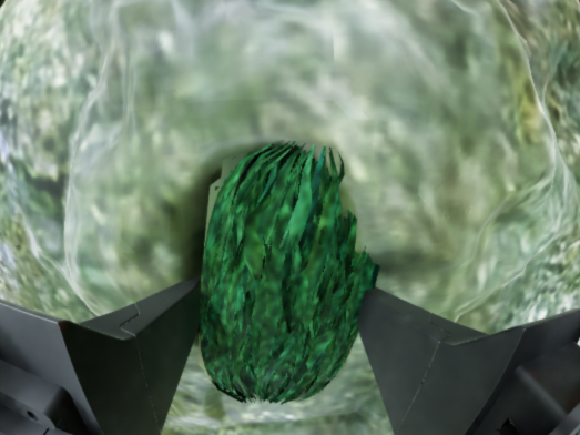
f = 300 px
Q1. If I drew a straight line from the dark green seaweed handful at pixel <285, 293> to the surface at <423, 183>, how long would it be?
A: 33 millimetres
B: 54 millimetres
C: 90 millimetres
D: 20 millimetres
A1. B

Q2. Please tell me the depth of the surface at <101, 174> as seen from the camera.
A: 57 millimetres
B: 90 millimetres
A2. B

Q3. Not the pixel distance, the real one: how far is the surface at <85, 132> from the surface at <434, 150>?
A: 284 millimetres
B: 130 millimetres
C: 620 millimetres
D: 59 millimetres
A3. B

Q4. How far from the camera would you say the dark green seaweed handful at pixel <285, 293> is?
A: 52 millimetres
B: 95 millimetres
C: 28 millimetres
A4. B

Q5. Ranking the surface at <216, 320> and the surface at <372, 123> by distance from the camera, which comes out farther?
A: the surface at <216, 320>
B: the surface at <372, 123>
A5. A

